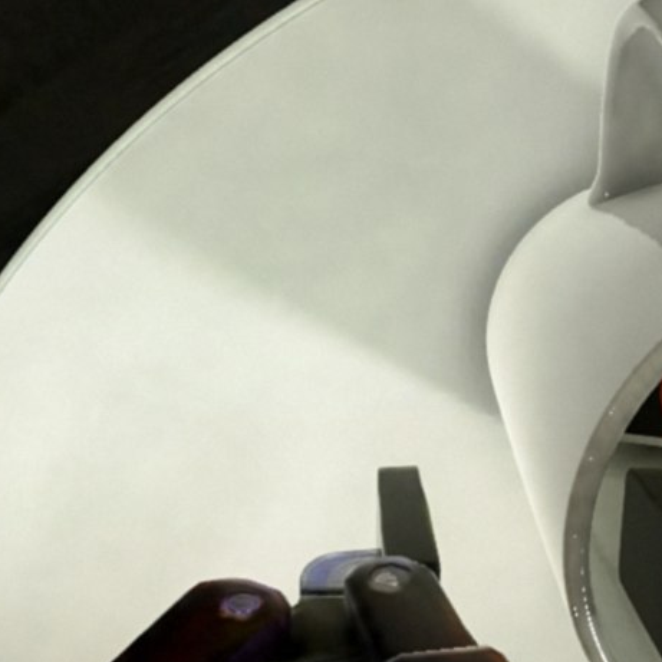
Operator: Depth to the spot at pixel (82, 409), please.
Robot: About 10.7 inches.
Operator: What distance separates the spot at pixel (295, 280) from the camera?
Robot: About 10.3 inches.
Operator: How far is the spot at pixel (55, 570) from the spot at pixel (36, 414)?
Robot: About 1.9 inches.
